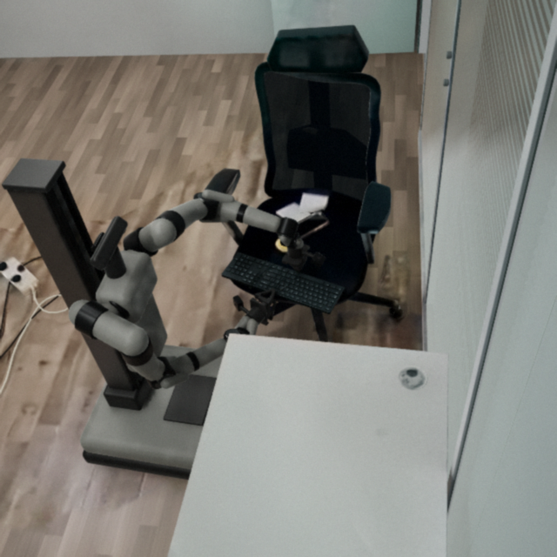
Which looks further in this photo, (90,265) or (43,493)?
(43,493)

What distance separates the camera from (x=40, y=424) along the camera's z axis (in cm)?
262.2

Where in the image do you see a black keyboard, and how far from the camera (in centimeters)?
(245, 270), 243.1 centimeters

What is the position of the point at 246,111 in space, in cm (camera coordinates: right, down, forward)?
(-19.0, -99.9, 395.1)

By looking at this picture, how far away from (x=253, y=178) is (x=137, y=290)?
1755 millimetres

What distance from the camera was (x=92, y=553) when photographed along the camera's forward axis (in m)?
2.255

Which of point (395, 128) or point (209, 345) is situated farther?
point (395, 128)

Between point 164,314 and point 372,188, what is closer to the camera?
point 372,188

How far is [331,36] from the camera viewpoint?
217.6 centimetres

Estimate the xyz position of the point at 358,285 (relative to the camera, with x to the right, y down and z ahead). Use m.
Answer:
(0.286, 0.023, 2.366)

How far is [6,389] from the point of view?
9.024ft

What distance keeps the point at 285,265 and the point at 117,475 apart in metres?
0.996

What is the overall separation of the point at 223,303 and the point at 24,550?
1243 millimetres

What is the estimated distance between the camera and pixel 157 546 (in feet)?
7.392

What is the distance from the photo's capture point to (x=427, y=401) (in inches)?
65.80

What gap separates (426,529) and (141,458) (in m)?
1.158

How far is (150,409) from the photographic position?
7.795 feet

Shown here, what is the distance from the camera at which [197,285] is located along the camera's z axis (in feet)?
9.986

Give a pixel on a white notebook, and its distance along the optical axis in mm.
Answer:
(316, 201), 2631 mm

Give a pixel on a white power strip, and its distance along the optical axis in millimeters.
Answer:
(28, 280), 3094 millimeters
